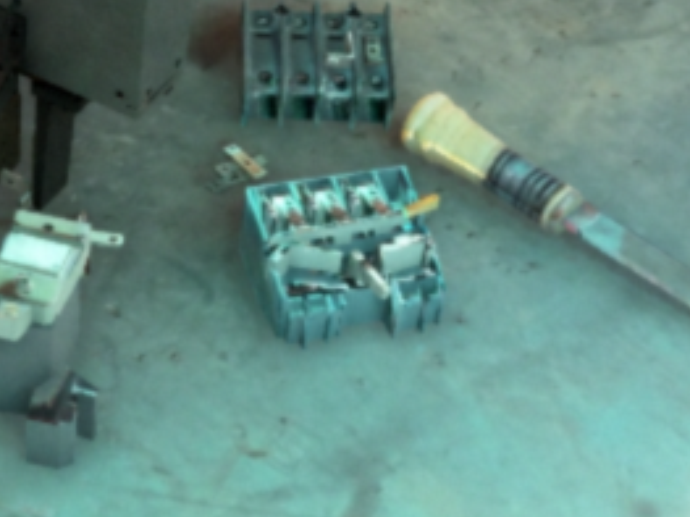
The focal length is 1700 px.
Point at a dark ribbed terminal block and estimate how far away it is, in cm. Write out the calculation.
Position in the image: (274, 90)
Edges: (238, 61), (395, 66)
Span in the image = √((395 − 238)² + (66 − 61)²) = 157 px
True span ≈ 8.8 cm
Distance = focal length × true span ÷ span in the image = 1700 × 8.8 ÷ 157 = 95.3 cm
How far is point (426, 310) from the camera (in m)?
0.84
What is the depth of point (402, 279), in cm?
84.2
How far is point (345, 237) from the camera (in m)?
0.84
